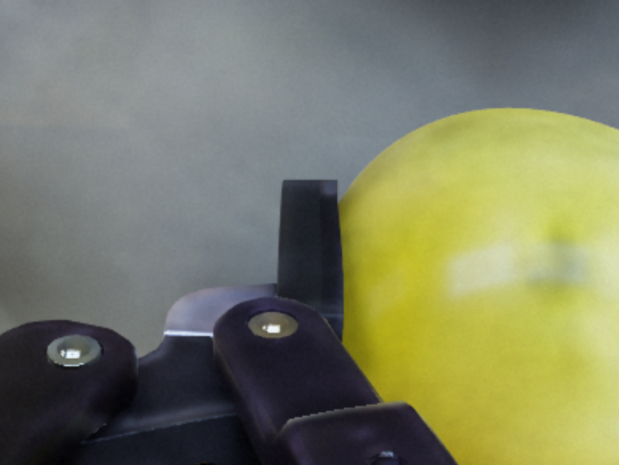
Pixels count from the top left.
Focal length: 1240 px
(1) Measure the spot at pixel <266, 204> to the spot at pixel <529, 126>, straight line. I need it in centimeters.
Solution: 9.5 cm
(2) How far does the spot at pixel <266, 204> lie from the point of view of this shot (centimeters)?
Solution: 24.3 cm
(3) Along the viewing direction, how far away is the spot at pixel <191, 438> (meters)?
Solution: 0.119 m
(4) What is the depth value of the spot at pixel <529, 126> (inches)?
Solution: 6.1 in
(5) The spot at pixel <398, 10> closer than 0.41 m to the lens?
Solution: yes
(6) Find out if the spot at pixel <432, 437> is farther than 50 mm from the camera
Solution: yes
